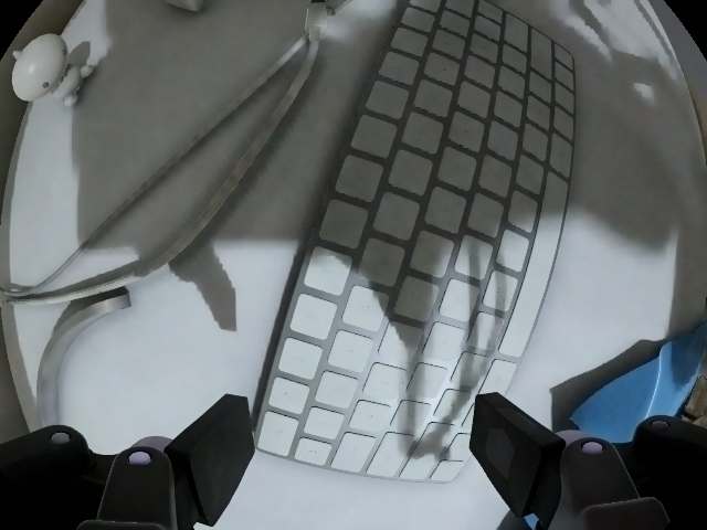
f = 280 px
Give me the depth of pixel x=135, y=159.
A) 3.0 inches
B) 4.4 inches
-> B
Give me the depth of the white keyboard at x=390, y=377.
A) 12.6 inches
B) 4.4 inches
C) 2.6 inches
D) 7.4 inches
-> B
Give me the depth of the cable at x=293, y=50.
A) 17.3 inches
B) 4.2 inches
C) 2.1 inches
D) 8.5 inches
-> B
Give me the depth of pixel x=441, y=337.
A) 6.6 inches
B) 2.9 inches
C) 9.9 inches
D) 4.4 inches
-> D
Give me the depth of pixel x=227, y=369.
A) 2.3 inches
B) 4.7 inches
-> B
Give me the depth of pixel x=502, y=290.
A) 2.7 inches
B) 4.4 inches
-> B
